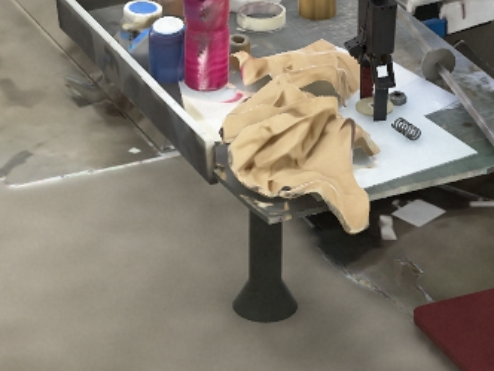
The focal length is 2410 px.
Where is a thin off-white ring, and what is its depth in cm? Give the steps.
Location: (274, 21)
Opposite edges: (238, 16), (285, 16)
Size in pixels = 285 - 238 = 47 px
Real size ≈ 9.0 cm
Depth = focal length · real size / size in pixels = 2410 · 9.0 / 47 = 461.5 cm
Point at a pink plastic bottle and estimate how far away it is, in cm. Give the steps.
Location: (198, 70)
Opposite edges: (186, 28), (227, 26)
Size in pixels = √((227 - 186)² + (28 - 26)²) = 41 px
Real size ≈ 7.4 cm
Depth = focal length · real size / size in pixels = 2410 · 7.4 / 41 = 435.0 cm
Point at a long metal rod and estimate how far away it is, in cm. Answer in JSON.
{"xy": [433, 63], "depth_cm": 436.0}
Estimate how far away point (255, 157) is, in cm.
403.6
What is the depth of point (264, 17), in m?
4.643
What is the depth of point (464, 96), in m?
4.256
